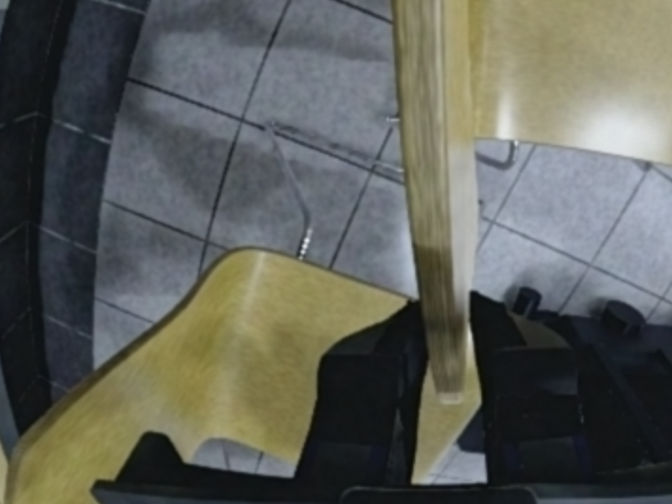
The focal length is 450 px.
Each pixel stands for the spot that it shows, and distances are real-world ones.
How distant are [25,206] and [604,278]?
61.36 inches

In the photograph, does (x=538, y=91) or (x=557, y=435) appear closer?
(x=557, y=435)

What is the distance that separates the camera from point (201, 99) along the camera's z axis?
0.895 meters

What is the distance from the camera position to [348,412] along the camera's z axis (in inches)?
3.50

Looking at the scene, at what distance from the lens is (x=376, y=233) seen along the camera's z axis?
1.000m

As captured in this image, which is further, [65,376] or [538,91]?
[65,376]

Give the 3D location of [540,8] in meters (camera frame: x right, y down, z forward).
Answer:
(0.206, -0.267, 0.395)

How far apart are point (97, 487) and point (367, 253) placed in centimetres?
95.7

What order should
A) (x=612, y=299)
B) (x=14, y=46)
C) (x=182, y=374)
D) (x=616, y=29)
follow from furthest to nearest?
(x=612, y=299)
(x=14, y=46)
(x=182, y=374)
(x=616, y=29)

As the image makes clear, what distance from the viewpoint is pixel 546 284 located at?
1025 millimetres

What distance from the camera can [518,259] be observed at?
3.286 feet

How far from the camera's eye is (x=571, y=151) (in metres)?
0.874

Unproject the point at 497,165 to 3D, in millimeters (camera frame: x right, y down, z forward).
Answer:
(199, -110, 525)

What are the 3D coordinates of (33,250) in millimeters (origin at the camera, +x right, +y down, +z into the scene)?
(-881, -7, 1095)

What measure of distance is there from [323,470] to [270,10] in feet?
2.969

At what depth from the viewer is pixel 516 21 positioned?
40.7 centimetres

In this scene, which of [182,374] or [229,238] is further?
[229,238]

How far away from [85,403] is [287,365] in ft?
1.228

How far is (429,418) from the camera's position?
62.0 centimetres

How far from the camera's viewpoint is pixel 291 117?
0.900 metres

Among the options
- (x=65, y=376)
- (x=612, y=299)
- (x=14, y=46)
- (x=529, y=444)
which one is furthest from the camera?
(x=65, y=376)

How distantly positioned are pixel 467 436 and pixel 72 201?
49.62 inches

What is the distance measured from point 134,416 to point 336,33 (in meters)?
0.747
